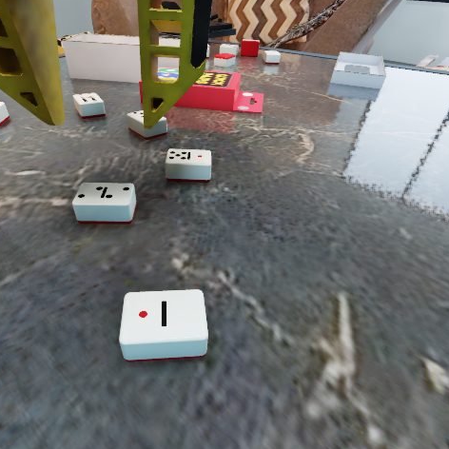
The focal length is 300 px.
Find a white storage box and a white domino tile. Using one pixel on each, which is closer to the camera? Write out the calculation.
White storage box: at (93, 54), depth ≈ 35.6 cm
White domino tile: at (151, 318), depth ≈ 10.3 cm
Comparison: 10.3 < 35.6
Answer: white domino tile
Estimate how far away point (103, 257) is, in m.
0.144
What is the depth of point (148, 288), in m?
0.131
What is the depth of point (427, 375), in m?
0.106
